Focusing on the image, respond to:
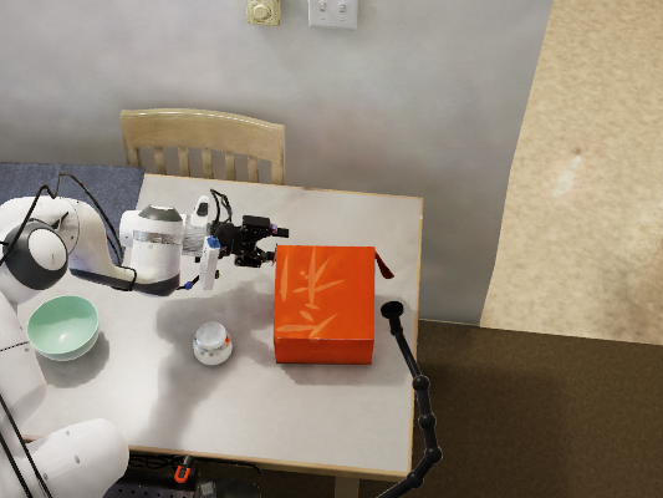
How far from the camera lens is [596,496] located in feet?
7.791

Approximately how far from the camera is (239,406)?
67.60 inches

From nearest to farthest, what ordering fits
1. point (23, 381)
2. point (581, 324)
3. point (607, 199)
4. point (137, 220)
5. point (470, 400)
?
point (23, 381), point (137, 220), point (470, 400), point (581, 324), point (607, 199)

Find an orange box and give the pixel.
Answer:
[332,300]

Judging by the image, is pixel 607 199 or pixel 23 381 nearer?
pixel 23 381

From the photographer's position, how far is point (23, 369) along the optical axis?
1204 mm

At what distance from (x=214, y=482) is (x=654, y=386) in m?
1.615

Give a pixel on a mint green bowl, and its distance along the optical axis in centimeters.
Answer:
(75,315), 183.1 centimeters

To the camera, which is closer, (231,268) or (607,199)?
(231,268)

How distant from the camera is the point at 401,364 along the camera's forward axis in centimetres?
178.2

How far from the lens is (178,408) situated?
1.713 m

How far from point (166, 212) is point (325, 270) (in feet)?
1.153

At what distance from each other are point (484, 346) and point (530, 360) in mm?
155

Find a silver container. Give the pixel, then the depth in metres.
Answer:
(212, 359), 1.757 metres

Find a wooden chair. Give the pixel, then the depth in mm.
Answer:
(144,126), 2091 mm

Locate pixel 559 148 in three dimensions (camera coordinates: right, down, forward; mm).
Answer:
(925, -407, 3286)

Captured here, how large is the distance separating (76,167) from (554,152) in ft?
6.353

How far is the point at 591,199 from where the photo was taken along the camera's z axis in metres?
3.113

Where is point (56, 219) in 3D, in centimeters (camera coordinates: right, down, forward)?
(-45.8, -4.9, 137.5)

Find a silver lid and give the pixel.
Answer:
(204, 334)

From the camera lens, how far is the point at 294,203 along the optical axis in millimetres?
2074

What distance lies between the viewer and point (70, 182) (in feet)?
6.925
